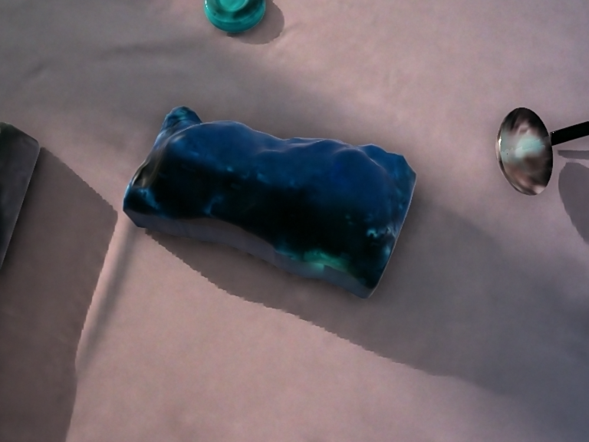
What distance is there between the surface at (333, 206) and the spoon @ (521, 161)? about 0.083 meters
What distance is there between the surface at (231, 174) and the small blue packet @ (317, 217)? about 0.035 meters
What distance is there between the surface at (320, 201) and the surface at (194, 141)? about 0.052 meters
